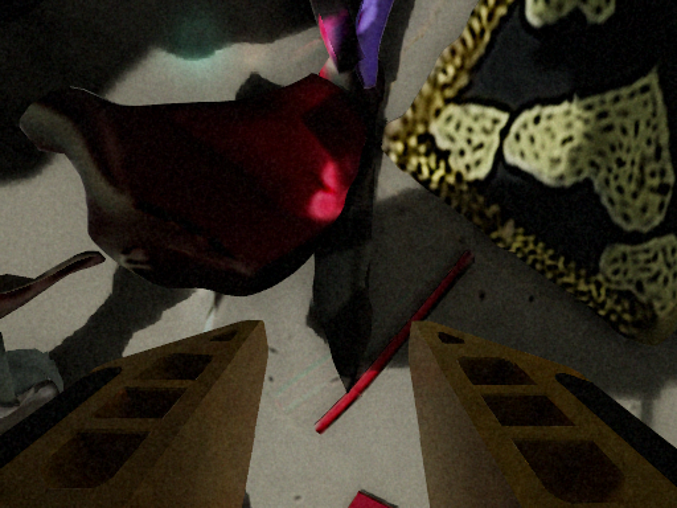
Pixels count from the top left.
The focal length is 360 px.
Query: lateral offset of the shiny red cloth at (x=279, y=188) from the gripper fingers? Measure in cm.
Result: 1.7 cm left.
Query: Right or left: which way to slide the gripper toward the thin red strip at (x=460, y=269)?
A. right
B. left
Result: A.
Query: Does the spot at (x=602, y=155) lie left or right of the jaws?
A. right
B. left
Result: A.
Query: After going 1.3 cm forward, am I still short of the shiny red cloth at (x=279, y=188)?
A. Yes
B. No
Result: A.
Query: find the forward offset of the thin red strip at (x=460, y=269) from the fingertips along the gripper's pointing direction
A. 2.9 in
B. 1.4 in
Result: B.
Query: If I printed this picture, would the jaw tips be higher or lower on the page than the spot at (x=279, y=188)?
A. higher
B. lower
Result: B.
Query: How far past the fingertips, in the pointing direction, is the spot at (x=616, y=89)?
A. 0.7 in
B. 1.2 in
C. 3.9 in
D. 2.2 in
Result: D.
